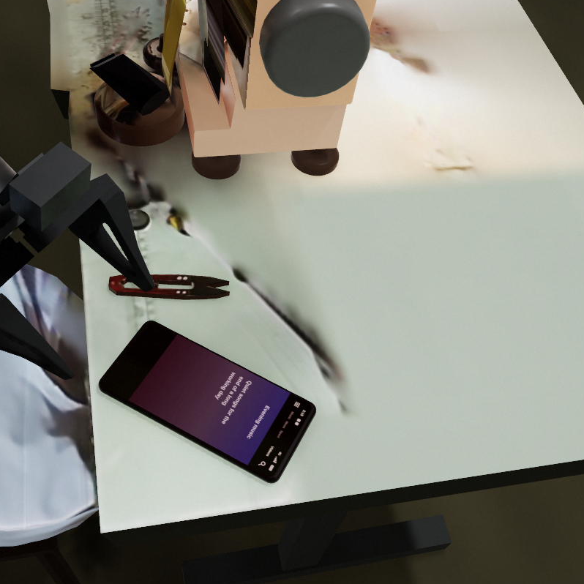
The range from the camera to the thread snips at (205, 287) is 617 mm.
Looking through the camera, the smartphone at (249, 422) is about 546 mm away.
Pixel (263, 124) sits 660 mm from the camera.
The camera depth at the sewing machine at (299, 50) is 546 mm.
Between pixel (264, 85) and the stool at (45, 552), the one lying at greater depth is the stool at (45, 552).
